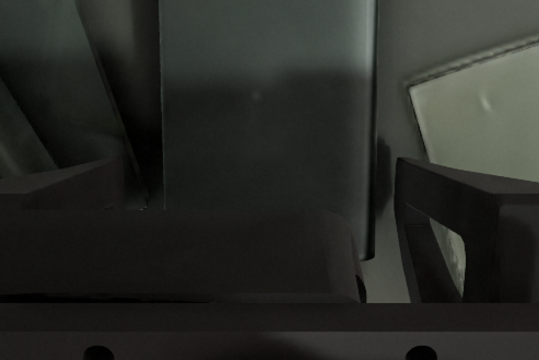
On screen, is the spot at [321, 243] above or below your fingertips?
below
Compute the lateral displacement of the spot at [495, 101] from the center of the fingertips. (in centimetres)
right by 5.9cm
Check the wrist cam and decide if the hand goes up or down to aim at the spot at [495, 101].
up
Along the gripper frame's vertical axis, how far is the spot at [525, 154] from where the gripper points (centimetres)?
up by 0.5cm
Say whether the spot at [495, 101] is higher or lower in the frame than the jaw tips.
higher
